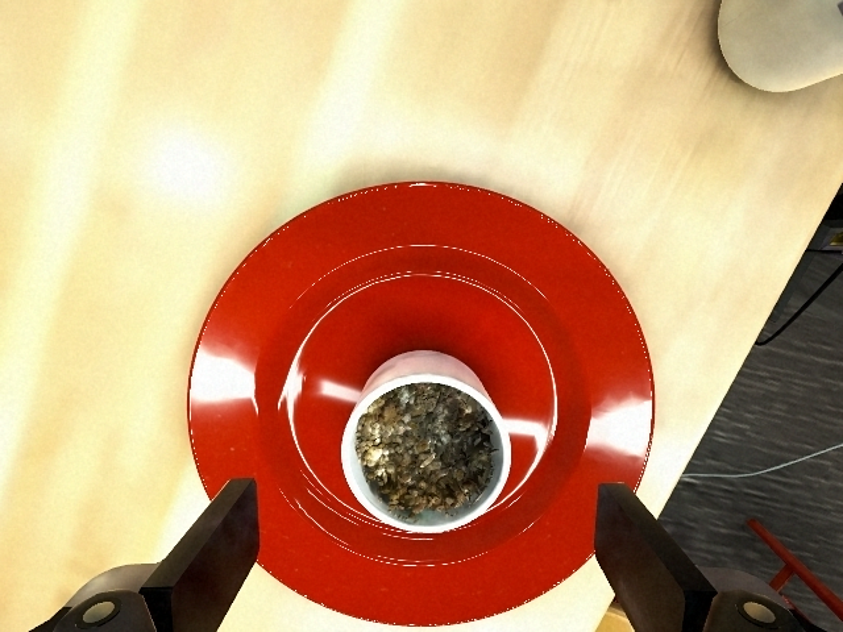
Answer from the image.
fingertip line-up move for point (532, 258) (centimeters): right by 6; up by 6
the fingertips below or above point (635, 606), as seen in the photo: above
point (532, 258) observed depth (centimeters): 25
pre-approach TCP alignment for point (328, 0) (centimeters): left by 5; up by 19
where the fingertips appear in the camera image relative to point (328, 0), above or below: below
